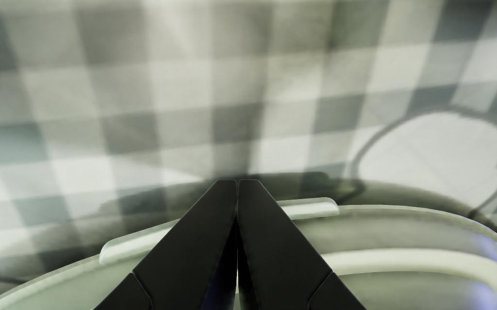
### Please give the horizontal and the vertical move that line up the jaws with the point at (416, 160).
right 1.7 inches, up 0.0 inches

### How far must the fingertips go to be at the point at (460, 202)?
about 2.7 inches

### Tell me the sideways distance I'd have to cover to line up with the point at (489, 16).
right 1.9 inches

### Along the approach axis only, how far from the fingertips to the point at (416, 160)?
about 0.6 inches

### What distance is the point at (489, 16) from the camera at?
about 3.2 inches

